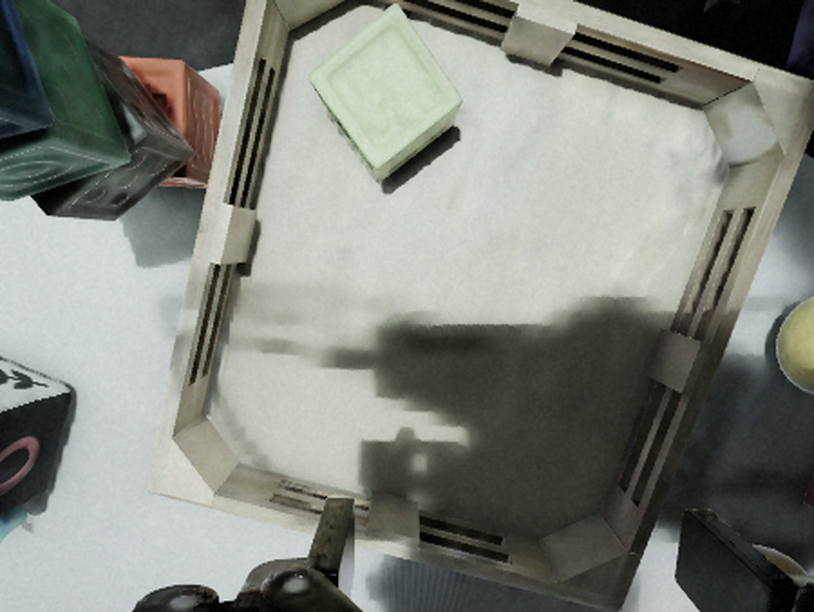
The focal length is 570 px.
Check whether the width of the green toy block at pixel (377, 102) is under 3 centimeters. (Y/N)
N
Estimate the true distance between the grey block at pixel (152, 142) and the wooden box tray at pixel (473, 377).
20.9 centimeters
what is distance of the green block at pixel (58, 156) to the camera
19.3 centimeters
Distance of the wooden box tray from the lens?
34.9 centimeters
